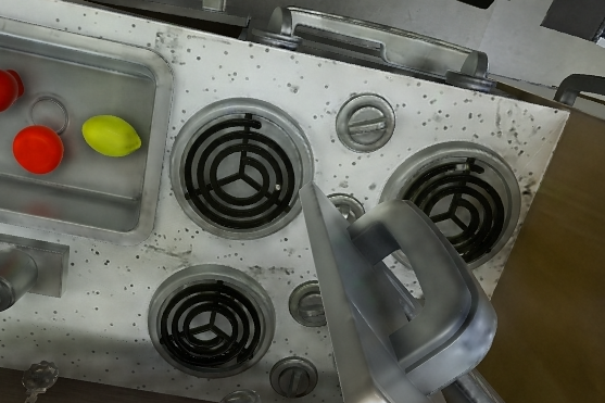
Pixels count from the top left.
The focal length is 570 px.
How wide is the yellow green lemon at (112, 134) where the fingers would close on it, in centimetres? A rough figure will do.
around 5 centimetres
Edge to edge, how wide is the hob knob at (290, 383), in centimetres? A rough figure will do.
around 4 centimetres
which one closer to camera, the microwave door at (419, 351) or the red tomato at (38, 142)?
the microwave door
